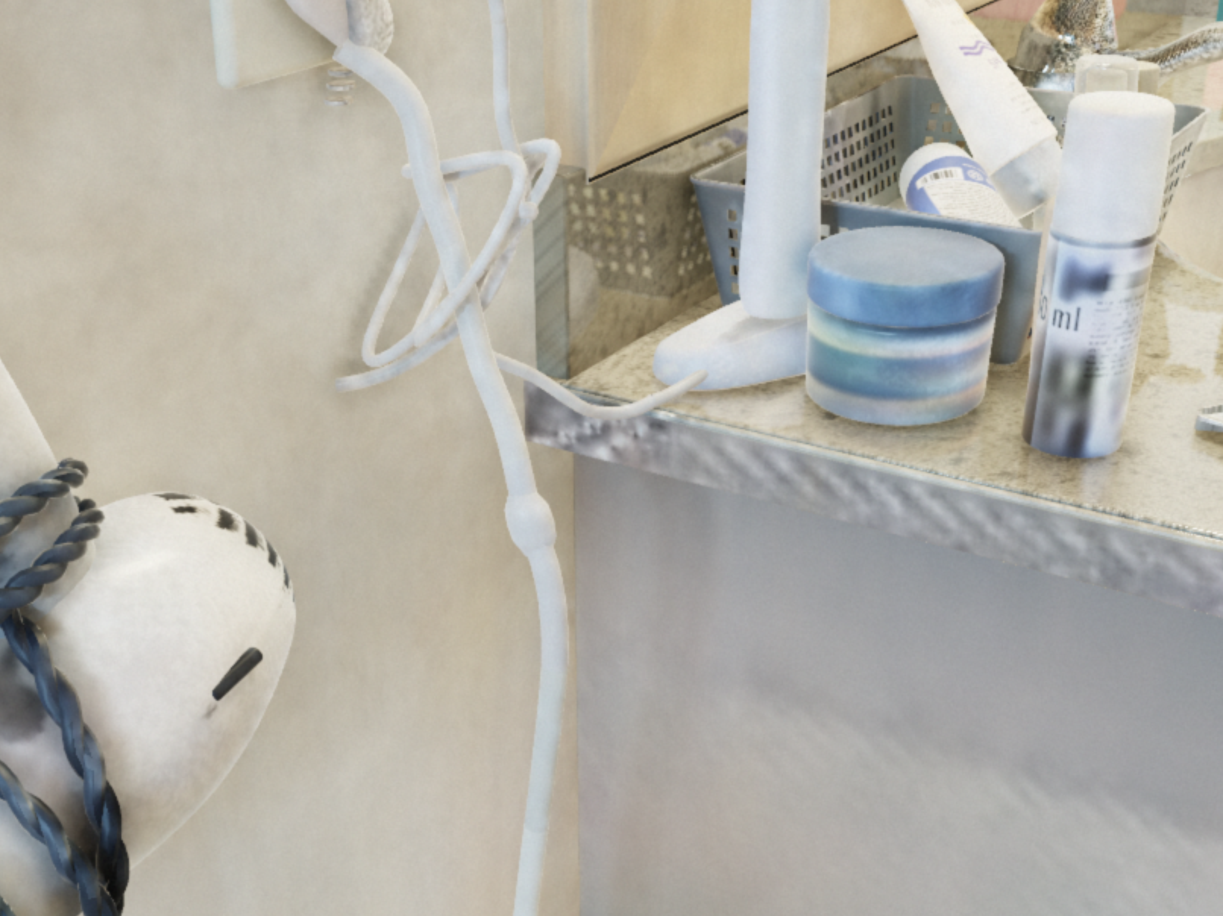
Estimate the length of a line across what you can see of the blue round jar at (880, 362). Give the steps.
Real size ≈ 6.6 cm
Edges: (806, 360), (987, 367)
Apparent size = √((987 − 806)² + (367 − 360)²) = 181 px
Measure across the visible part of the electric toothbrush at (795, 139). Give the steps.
Real size ≈ 2.7 cm
Edges: (748, 138), (822, 141)
Apparent size = √((822 − 748)² + (141 − 138)²) = 74 px
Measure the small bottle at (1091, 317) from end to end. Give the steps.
Real size ≈ 7.7 cm
Edges: (1071, 457), (1102, 241)
Apparent size = √((1102 − 1071)² + (457 − 241)²) = 218 px
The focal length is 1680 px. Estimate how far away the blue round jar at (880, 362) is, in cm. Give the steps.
Depth = focal length × real size ÷ apparent size = 1680 × 6.6 ÷ 181 = 61.3 cm
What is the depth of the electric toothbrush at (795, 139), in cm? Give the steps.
Depth = focal length × real size ÷ apparent size = 1680 × 2.7 ÷ 74 = 61.3 cm
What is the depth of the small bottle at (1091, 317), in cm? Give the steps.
Depth = focal length × real size ÷ apparent size = 1680 × 7.7 ÷ 218 = 59.3 cm
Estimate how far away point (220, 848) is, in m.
0.58
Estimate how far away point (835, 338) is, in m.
0.61
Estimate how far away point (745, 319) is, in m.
0.67
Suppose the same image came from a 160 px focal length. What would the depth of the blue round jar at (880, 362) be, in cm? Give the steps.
Depth = focal length × real size ÷ apparent size = 160 × 6.6 ÷ 181 = 5.8 cm
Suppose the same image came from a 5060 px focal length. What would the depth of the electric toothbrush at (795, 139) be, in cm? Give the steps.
Depth = focal length × real size ÷ apparent size = 5060 × 2.7 ÷ 74 = 184.6 cm
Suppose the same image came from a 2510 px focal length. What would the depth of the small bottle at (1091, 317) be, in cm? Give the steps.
Depth = focal length × real size ÷ apparent size = 2510 × 7.7 ÷ 218 = 88.7 cm
